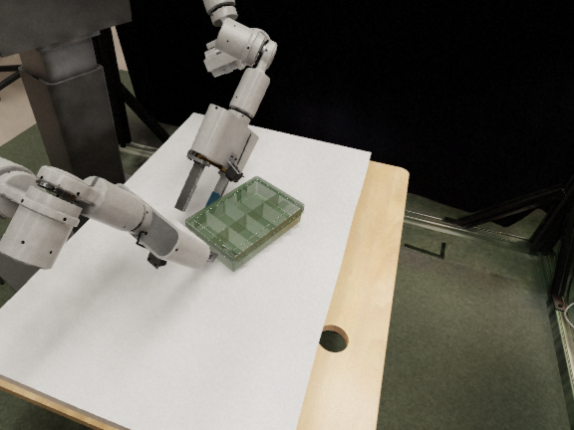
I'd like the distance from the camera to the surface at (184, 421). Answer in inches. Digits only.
21.8
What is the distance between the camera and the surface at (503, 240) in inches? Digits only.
73.3
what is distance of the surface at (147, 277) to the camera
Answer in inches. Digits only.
28.6
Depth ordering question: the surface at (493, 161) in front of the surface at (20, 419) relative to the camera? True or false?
False
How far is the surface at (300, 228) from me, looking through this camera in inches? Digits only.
33.8
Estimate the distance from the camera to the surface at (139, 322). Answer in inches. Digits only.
25.9
